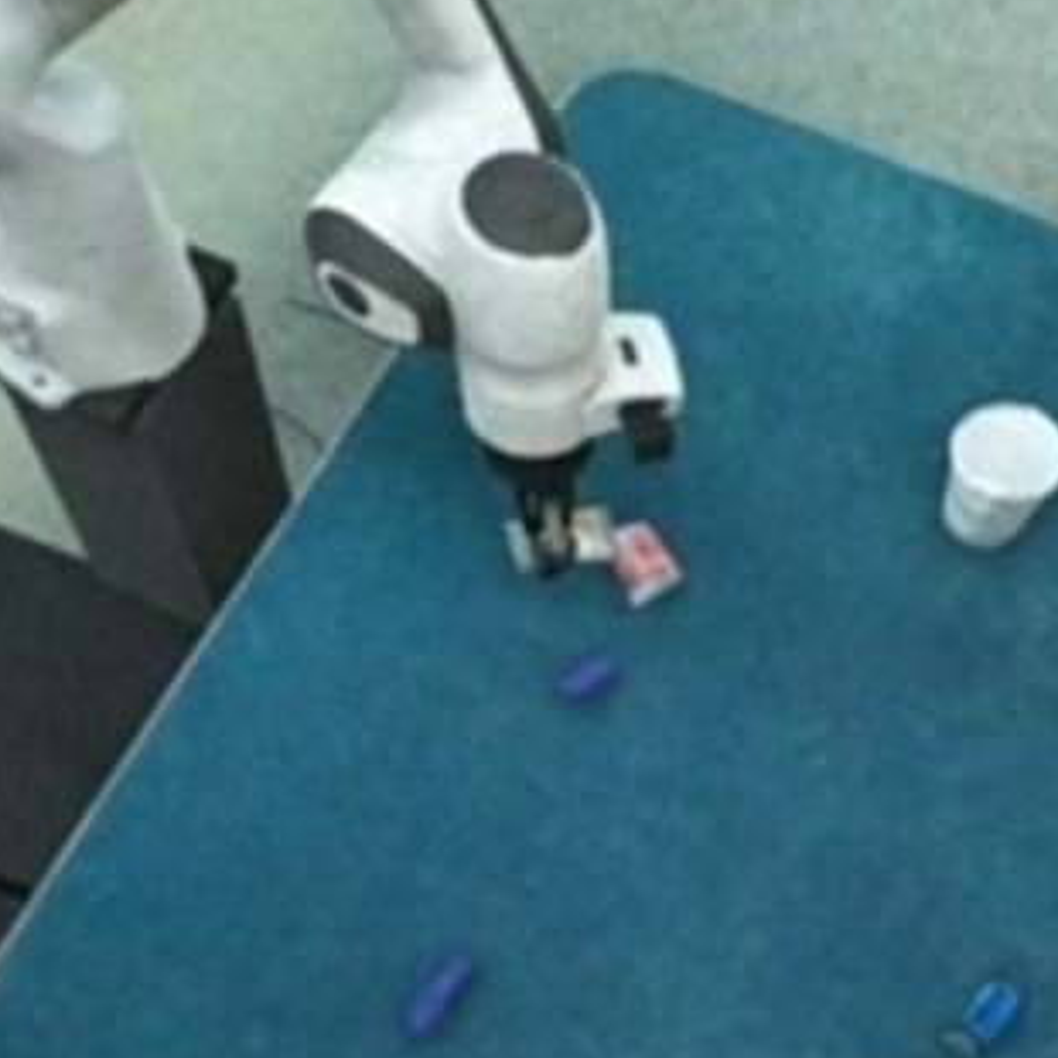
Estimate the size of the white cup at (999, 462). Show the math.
True span ≈ 10.7 cm
Opposite edges: (947, 525), (1040, 416)
Span in the image = √((1040 - 947)² + (525 - 416)²) = 143 px
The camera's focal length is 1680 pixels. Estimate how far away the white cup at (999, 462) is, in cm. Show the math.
Depth = focal length · true span / span in the image = 1680 · 10.7 / 143 = 125.7 cm
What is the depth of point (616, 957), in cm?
110.8
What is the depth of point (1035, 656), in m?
1.224
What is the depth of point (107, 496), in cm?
143.3
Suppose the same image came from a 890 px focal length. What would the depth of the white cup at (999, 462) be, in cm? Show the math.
Depth = focal length · true span / span in the image = 890 · 10.7 / 143 = 66.6 cm
